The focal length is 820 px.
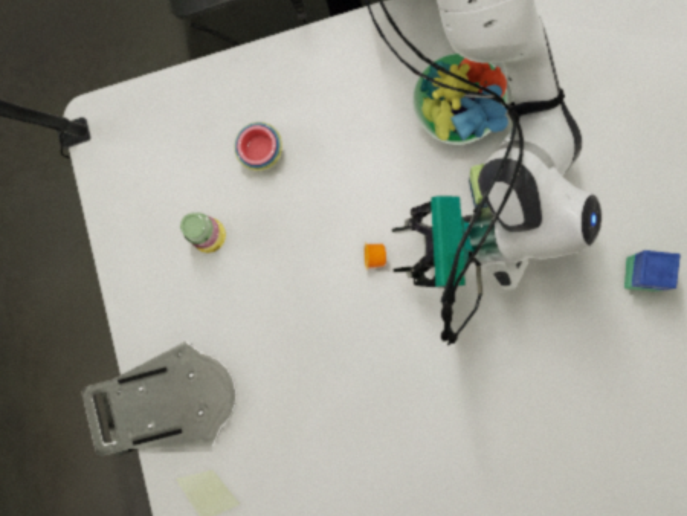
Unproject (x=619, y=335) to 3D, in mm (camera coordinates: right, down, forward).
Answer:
(458, 130, 1408)

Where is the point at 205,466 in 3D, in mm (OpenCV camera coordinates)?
(-249, 376, 1444)

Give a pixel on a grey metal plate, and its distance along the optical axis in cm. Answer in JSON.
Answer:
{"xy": [150, 411], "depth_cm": 144.4}

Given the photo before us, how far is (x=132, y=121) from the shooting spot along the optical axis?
1522 mm

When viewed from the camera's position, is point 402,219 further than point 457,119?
Yes

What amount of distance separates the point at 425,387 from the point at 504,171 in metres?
0.465

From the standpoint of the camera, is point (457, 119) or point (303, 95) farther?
point (303, 95)

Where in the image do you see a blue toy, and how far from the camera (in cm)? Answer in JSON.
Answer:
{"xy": [467, 121], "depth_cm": 135.5}

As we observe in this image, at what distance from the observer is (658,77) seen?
1.447 meters

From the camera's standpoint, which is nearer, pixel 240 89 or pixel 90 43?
pixel 240 89

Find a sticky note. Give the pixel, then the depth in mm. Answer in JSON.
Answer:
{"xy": [199, 486], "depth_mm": 1439}

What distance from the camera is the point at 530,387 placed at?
1.411 meters

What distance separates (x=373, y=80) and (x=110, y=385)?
72.7 cm

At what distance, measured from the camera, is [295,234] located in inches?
58.01

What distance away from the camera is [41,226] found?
84.98 inches

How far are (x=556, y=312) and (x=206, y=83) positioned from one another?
2.448 ft

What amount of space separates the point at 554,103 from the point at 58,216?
4.771 feet

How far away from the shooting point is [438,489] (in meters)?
1.406

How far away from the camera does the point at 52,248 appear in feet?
7.053

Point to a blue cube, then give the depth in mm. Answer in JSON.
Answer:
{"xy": [643, 275], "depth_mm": 1308}

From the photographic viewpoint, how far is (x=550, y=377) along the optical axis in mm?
1410
